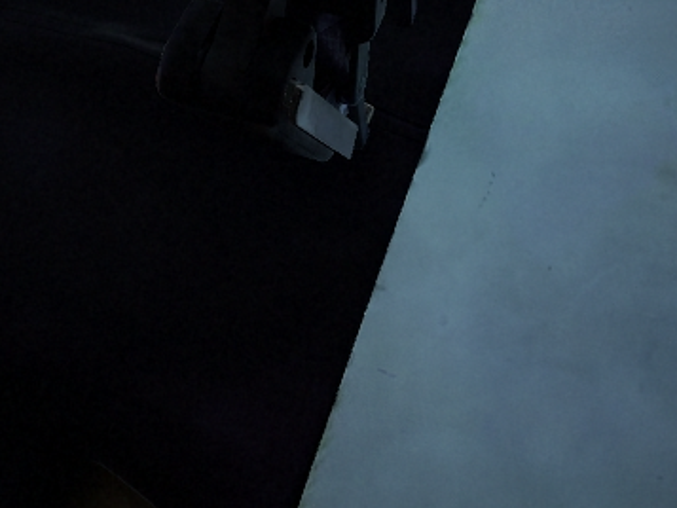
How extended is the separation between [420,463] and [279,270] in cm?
8.0

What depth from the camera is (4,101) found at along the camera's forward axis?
317 mm

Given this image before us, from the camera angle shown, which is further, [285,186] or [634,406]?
[285,186]

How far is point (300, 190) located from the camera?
0.306 metres

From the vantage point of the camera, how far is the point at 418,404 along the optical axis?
0.270 metres

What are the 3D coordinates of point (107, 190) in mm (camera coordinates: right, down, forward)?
(-87, -24, 304)

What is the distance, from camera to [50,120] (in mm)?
316

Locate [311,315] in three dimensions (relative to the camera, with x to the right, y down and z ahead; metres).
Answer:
(-0.009, 0.021, 0.283)

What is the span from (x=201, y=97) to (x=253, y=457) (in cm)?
14.1

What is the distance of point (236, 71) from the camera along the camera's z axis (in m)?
0.162

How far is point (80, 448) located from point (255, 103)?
0.165m

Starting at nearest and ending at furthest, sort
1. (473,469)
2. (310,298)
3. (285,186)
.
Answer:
(473,469) < (310,298) < (285,186)

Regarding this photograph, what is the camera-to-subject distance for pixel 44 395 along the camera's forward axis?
0.897 feet

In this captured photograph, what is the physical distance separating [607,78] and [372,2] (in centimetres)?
14.1

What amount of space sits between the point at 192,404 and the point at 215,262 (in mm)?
51

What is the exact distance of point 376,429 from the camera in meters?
0.268

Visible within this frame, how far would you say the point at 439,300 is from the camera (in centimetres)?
28.1

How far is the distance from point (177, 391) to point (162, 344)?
17 mm

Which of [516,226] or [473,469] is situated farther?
[516,226]

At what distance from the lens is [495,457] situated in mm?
263

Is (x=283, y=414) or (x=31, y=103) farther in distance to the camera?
(x=31, y=103)

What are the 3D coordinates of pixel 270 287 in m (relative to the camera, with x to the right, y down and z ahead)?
(-0.024, 0.012, 0.286)

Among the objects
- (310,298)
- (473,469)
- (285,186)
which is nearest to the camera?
(473,469)
